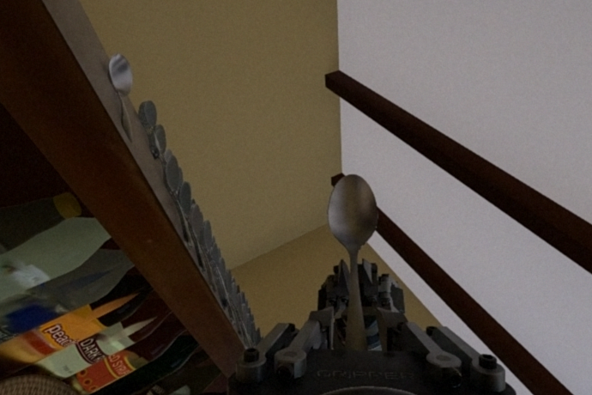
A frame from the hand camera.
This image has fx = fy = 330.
### Find: distance between gripper tips and the silver spoon seen at 360,225. Answer in mm. Digits only.
87

### What's the hand-relative offset to the spoon seen at 172,185 (mm)? Digits only. Use signs: + is right and down and forward.
[-260, -102, +250]

### how far to strafe and how far to raise or lower to aim at the slim bottle seen at 34,216
Answer in mm. Digits only. Count right and down as positive.
[-341, -59]

